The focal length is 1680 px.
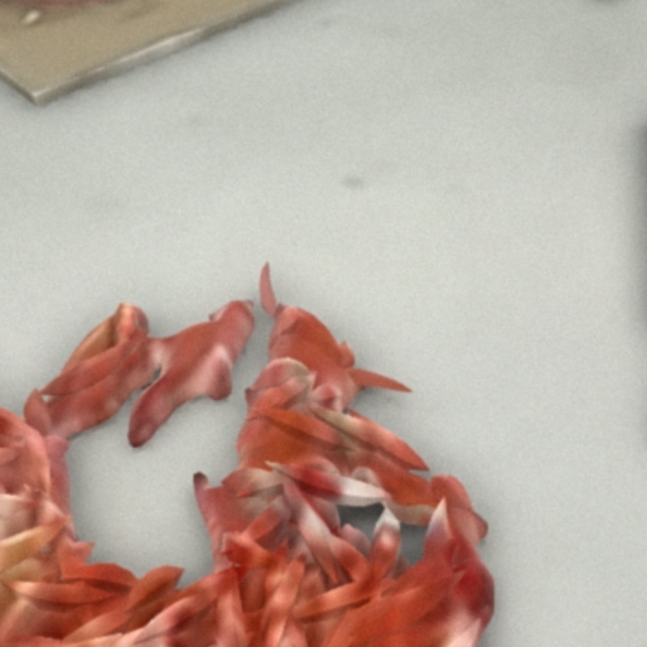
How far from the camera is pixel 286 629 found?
23.9 cm

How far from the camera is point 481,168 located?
32.9 cm

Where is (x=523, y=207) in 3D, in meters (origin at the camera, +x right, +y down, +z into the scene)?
(0.038, -0.022, 0.320)

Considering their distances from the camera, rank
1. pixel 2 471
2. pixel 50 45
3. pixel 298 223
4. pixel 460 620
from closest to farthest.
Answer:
pixel 460 620 → pixel 2 471 → pixel 298 223 → pixel 50 45

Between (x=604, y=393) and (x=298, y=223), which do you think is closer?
(x=604, y=393)

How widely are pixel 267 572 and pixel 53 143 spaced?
12.5 centimetres

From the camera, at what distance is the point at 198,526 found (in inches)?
10.44

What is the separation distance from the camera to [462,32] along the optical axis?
364mm

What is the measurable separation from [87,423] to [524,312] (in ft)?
0.26

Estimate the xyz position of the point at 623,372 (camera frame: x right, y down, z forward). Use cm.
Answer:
(5.1, 0.8, 28.7)

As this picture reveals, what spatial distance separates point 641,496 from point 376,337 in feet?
0.18

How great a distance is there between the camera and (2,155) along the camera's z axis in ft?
1.11

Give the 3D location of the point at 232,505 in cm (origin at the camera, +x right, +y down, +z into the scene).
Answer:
(-1.4, 2.8, 26.2)

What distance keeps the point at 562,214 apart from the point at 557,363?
40mm

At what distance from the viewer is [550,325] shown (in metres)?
0.30

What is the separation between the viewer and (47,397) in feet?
0.94

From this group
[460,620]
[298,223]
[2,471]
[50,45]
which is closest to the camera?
[460,620]

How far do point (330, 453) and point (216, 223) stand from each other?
0.224 feet

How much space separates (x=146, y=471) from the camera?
0.899 feet

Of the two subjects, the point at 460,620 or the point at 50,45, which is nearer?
the point at 460,620

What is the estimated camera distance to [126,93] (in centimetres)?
35.2

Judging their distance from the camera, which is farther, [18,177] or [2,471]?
[18,177]

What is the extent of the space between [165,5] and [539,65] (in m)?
0.08
